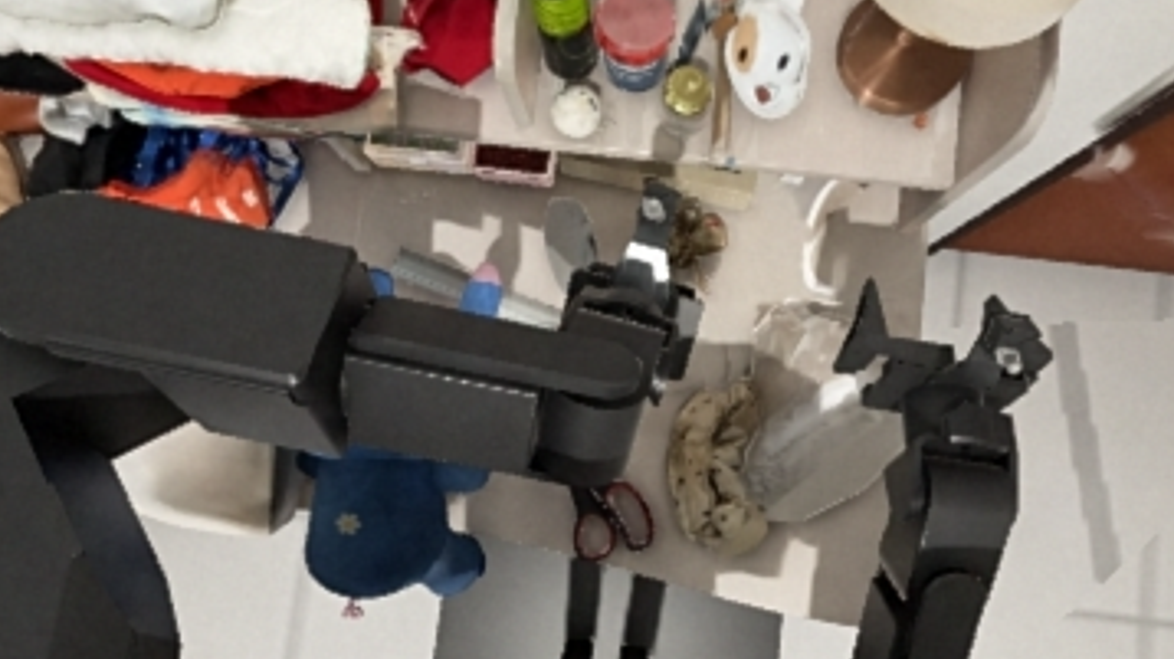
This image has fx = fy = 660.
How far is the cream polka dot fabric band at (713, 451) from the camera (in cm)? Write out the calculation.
Physical size: about 17.2 cm
Edge pixels: (709, 390), (722, 556)
Size in pixels = sqrt((722 - 709)^2 + (556 - 390)^2) = 167 px
Depth = focal length * physical size / size in pixels = 660 * 17.2 / 167 = 68.0 cm
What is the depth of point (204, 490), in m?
0.601
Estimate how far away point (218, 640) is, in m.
1.422
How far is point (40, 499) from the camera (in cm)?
28.0
